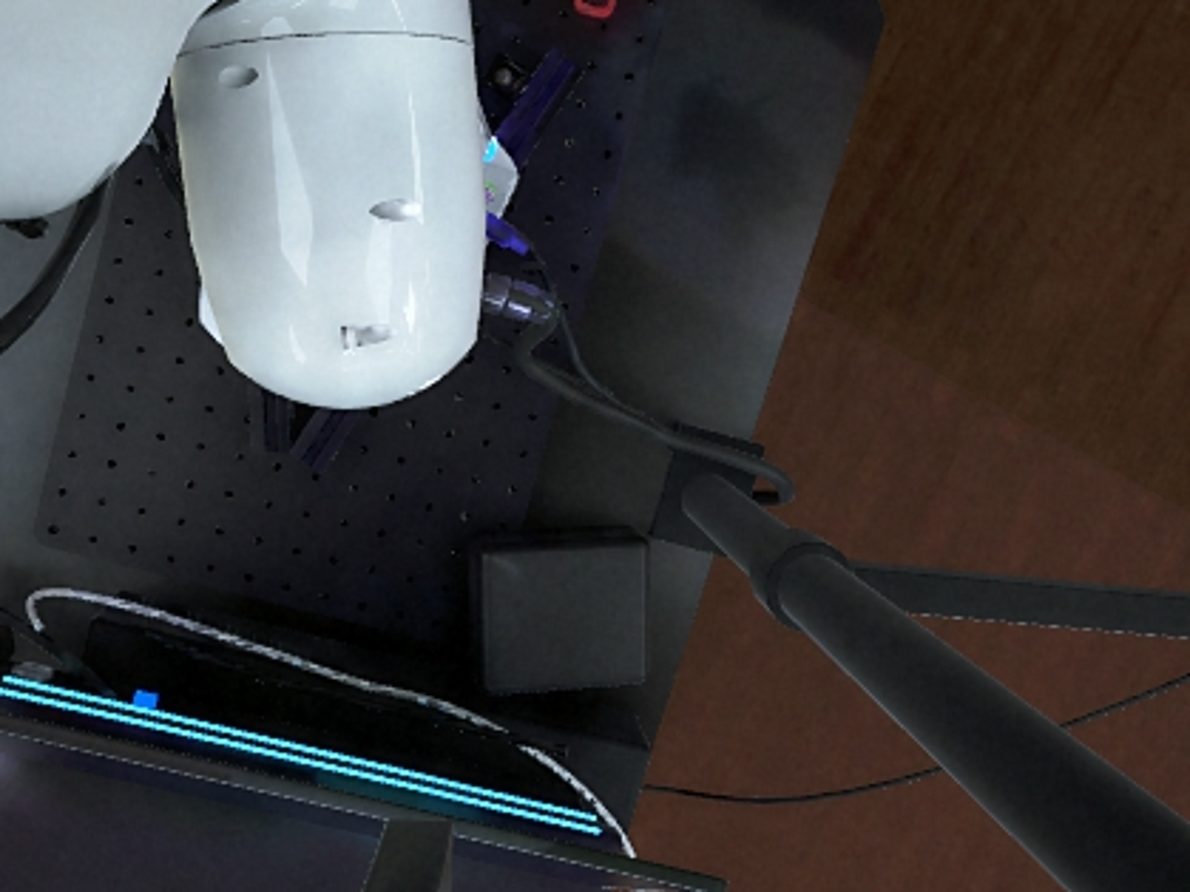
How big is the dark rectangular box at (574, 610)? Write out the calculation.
Real size ≈ 11.8 cm
Opposite edges: (469, 610), (650, 610)
Size in the image = 650 - 469 = 181 px
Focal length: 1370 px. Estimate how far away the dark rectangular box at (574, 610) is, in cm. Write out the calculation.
Distance = focal length * real size / size in the image = 1370 * 11.8 / 181 = 89.3 cm
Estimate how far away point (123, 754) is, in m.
0.541
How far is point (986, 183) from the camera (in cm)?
176.9
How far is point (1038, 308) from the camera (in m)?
1.802
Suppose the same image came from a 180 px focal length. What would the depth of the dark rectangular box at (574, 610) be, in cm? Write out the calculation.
Distance = focal length * real size / size in the image = 180 * 11.8 / 181 = 11.7 cm
